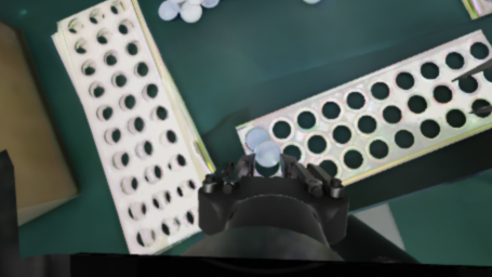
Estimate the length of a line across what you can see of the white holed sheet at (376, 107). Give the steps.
Physical size ≈ 12.1 cm
Opposite edges: (364, 76), (398, 164)
Size in the image = √((398 - 364)² + (164 - 76)²) = 94 px
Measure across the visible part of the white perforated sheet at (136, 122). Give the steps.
Physical size ≈ 12.6 cm
Opposite edges: (92, 137), (179, 109)
Size in the image = √((179 - 92)² + (137 - 109)²) = 91 px
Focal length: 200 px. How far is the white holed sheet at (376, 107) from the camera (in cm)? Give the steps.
Depth = focal length · physical size / size in the image = 200 · 12.1 / 94 = 25.7 cm
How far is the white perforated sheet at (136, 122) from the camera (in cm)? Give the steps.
Depth = focal length · physical size / size in the image = 200 · 12.6 / 91 = 27.7 cm
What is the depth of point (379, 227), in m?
0.804
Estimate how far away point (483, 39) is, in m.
0.268
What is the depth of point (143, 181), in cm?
26.5
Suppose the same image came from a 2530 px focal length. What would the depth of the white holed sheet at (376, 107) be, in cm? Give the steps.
Depth = focal length · physical size / size in the image = 2530 · 12.1 / 94 = 325.7 cm
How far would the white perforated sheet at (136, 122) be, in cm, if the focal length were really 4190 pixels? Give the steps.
Depth = focal length · physical size / size in the image = 4190 · 12.6 / 91 = 580.2 cm
